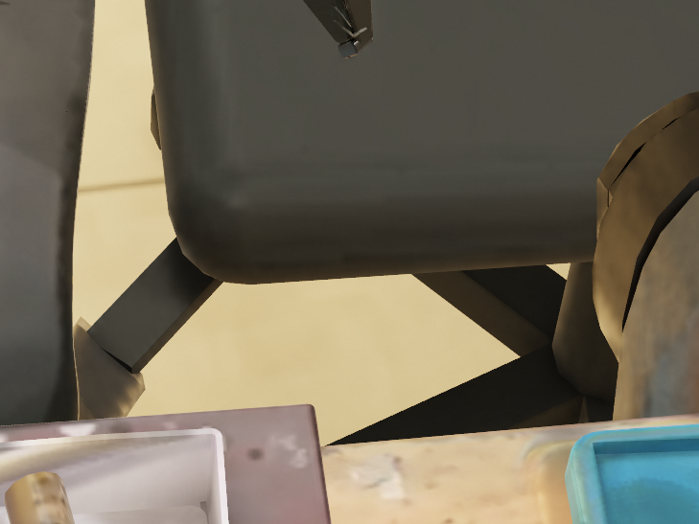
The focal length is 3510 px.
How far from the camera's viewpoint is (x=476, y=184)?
4.263 feet

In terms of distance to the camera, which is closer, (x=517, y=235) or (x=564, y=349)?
(x=517, y=235)

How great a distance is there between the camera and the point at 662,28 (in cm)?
134.0

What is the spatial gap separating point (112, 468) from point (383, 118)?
2.108 ft

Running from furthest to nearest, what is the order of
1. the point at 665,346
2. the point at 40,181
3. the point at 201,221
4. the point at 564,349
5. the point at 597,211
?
the point at 564,349 → the point at 201,221 → the point at 40,181 → the point at 597,211 → the point at 665,346

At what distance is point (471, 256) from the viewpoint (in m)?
1.316

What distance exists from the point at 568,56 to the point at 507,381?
301 millimetres

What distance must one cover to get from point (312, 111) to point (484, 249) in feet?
0.271

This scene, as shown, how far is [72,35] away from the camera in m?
1.167

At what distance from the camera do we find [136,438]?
2.185ft

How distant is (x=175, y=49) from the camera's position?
4.372 ft

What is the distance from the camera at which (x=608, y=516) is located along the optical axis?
81.6cm

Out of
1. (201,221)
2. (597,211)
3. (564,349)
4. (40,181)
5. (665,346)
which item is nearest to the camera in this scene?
(665,346)

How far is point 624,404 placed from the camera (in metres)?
0.963

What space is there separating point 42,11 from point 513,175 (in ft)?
0.706

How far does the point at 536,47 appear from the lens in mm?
1331

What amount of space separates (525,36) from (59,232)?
0.868 feet

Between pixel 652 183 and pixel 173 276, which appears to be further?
pixel 173 276

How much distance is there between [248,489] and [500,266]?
0.619 metres

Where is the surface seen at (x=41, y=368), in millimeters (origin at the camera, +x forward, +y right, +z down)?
(1125, -99, 34)

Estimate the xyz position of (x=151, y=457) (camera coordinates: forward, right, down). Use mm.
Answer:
(673, -38, 37)

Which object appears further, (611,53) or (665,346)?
(611,53)

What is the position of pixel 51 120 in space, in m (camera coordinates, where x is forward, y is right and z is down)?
(1.151, -0.098, -0.047)
